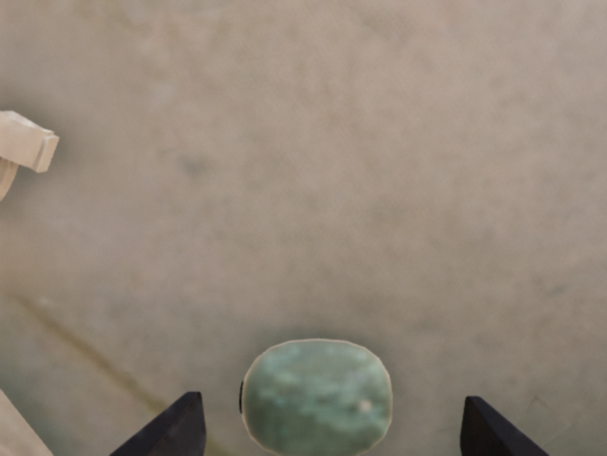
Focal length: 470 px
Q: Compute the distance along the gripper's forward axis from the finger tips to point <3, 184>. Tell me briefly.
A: About 0.8 inches, forward only.
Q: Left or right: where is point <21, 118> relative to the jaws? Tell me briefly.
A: Left for point <21, 118>.
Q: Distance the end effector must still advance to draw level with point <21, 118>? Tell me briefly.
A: About 0.9 inches.
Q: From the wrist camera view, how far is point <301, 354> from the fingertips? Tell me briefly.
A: Something like 0.6 inches.
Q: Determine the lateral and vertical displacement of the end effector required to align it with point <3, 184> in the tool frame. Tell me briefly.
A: Go 3.0 inches left and 1.8 inches up.
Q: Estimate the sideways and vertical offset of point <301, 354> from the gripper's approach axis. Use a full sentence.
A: It's 0.3 inches left and 0.4 inches up in the gripper's frame.
